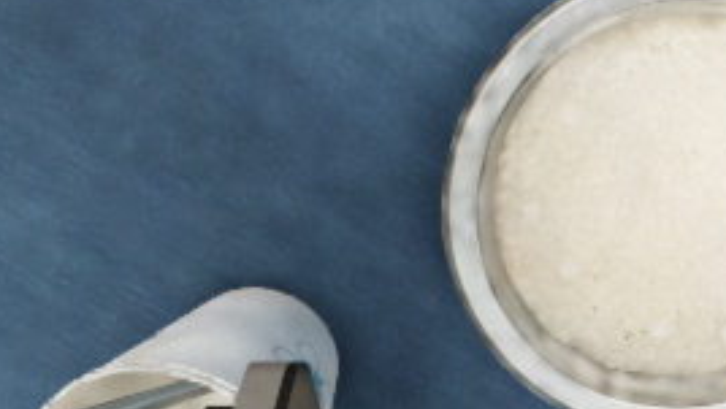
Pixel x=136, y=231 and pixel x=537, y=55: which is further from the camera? pixel x=136, y=231
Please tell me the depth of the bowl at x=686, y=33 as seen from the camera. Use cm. 24.8
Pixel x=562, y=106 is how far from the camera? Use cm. 25.6
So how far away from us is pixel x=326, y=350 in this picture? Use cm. 29.8
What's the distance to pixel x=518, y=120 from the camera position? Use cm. 26.1
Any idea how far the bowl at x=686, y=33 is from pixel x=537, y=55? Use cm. 4.5
